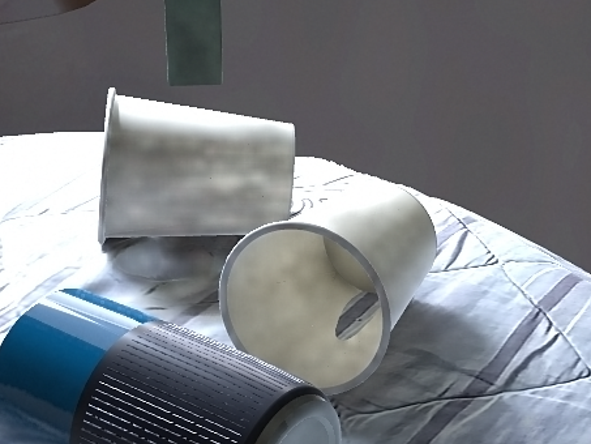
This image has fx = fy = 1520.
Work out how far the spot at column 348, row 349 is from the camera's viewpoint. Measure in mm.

622 mm

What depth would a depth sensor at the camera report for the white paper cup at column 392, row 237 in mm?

604 mm

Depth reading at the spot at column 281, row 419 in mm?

484 mm

